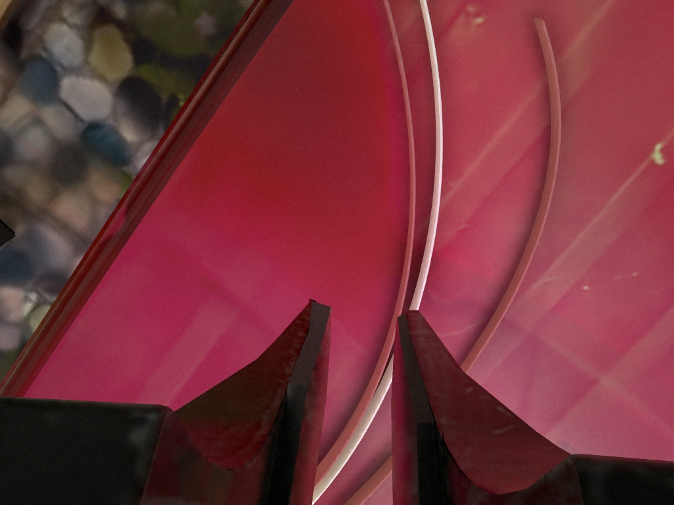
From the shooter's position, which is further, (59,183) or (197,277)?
(59,183)

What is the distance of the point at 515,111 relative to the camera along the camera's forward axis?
0.20 metres

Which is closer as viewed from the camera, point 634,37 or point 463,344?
point 634,37

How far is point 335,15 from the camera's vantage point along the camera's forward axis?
0.19 m

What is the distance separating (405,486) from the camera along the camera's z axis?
109 millimetres

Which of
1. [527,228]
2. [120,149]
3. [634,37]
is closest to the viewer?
[634,37]

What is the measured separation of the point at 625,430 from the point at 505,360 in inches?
1.99

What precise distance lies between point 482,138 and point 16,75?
61.9 centimetres

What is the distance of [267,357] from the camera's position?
0.11 m

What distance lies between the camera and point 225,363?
0.23 metres

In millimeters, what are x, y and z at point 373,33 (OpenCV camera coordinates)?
(10, -60, 196)

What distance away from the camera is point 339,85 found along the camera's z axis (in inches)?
7.90

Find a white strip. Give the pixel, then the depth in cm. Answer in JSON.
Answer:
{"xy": [428, 256], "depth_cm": 21.1}

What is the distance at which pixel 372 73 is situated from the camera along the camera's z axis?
200 millimetres

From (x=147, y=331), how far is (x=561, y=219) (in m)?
0.13

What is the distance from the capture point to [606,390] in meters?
0.24

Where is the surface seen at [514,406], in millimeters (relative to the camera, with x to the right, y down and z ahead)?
(59, 51, 239)

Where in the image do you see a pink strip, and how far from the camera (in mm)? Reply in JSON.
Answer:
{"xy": [338, 450], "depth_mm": 237}

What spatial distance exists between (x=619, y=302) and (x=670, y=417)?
4.8 cm
